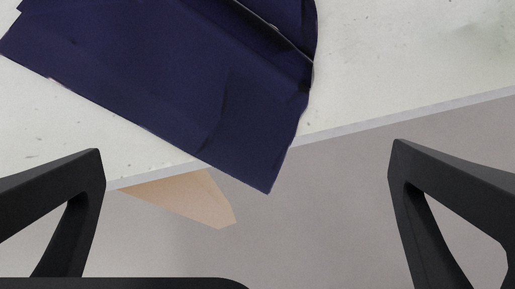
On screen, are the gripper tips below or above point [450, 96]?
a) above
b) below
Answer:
b
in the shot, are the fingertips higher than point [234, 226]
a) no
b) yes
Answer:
b
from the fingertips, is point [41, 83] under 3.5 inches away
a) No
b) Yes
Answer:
a
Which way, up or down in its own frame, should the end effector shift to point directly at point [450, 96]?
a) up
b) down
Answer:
b
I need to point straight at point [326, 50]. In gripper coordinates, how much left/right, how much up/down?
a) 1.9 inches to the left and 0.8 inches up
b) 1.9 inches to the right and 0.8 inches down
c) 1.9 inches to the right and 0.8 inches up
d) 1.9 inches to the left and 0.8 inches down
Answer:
b
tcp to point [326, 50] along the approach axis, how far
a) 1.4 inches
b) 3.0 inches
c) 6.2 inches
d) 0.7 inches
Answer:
c
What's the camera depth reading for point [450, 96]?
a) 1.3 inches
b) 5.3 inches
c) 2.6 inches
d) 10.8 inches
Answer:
d
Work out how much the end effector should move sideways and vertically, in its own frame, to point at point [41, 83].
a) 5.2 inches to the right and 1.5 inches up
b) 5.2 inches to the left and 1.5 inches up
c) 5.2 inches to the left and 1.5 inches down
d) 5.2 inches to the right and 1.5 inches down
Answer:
c
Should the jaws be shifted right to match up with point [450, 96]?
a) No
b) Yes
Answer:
b
